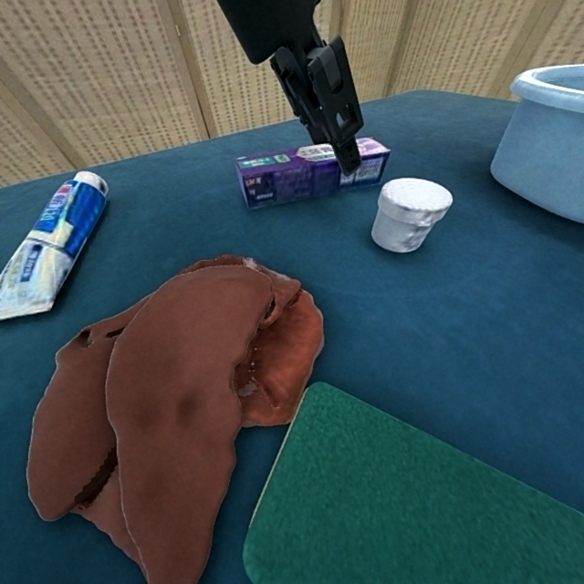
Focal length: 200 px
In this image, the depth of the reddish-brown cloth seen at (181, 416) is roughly 97 millimeters.
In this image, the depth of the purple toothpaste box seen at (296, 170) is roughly 225 millimeters.
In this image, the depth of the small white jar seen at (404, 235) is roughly 173 millimeters.
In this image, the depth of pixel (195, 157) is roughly 356 millimeters.
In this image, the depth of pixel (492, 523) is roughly 68 millimeters.
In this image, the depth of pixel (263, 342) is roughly 131 millimeters.
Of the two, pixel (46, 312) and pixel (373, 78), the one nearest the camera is pixel (46, 312).
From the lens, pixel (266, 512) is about 72 millimeters away.
